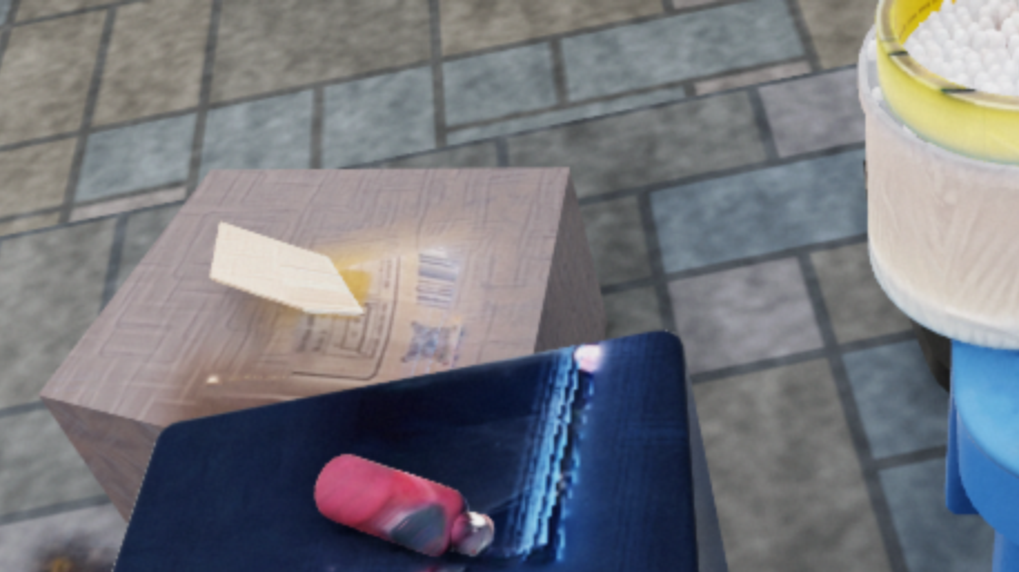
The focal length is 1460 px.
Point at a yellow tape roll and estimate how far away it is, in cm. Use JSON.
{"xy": [977, 114], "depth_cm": 36.6}
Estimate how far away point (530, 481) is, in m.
0.653
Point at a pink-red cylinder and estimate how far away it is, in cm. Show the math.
Location: (406, 501)
Edge pixels: (318, 478), (493, 540)
Apparent size = √((493 − 318)² + (540 − 478)²) = 186 px
Real size ≈ 8.2 cm
Depth = focal length × real size ÷ apparent size = 1460 × 8.2 ÷ 186 = 64.4 cm
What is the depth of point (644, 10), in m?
1.474
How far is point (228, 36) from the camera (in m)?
1.544
